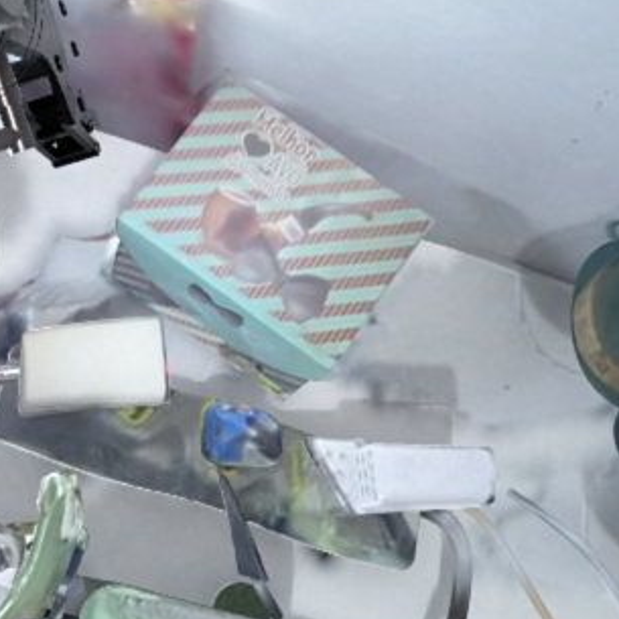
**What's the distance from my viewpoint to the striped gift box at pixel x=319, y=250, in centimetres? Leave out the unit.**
55.3

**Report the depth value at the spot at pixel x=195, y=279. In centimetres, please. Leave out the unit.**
54.2

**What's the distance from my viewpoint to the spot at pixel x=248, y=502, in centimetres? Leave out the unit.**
57.3

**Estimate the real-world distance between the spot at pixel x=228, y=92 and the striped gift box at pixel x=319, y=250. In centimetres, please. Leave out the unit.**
9.6

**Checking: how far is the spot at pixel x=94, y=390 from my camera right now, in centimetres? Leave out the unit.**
52.7

